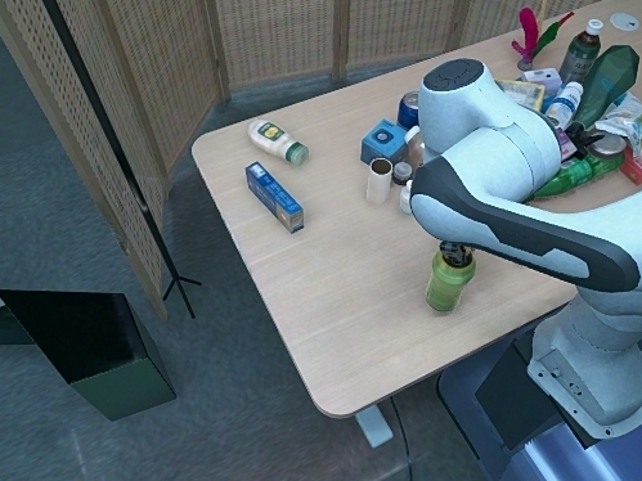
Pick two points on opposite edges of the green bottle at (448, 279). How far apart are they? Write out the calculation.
Actual size ≈ 6.0 cm
Opposite edges: (431, 275), (466, 283)
Apparent size = sqrt((466 - 431)^2 + (283 - 275)^2) = 36 px
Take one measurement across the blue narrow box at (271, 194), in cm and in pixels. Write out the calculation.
Actual size ≈ 17.0 cm
Opposite edges: (246, 167), (303, 228)
Apparent size = sqrt((303 - 246)^2 + (228 - 167)^2) = 83 px
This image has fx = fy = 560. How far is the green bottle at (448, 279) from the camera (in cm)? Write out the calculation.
Distance from the camera = focal length * actual size / apparent size = 560 * 6.0 / 36 = 93.3 cm
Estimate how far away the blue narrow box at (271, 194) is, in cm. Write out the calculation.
Distance from the camera = focal length * actual size / apparent size = 560 * 17.0 / 83 = 114.7 cm
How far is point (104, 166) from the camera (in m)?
1.324
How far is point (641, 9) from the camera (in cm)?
155.8
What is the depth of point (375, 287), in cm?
107.4
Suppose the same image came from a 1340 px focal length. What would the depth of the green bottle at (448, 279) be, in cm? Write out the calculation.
Distance from the camera = focal length * actual size / apparent size = 1340 * 6.0 / 36 = 223.3 cm
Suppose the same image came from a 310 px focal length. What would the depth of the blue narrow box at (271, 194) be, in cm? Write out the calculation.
Distance from the camera = focal length * actual size / apparent size = 310 * 17.0 / 83 = 63.5 cm
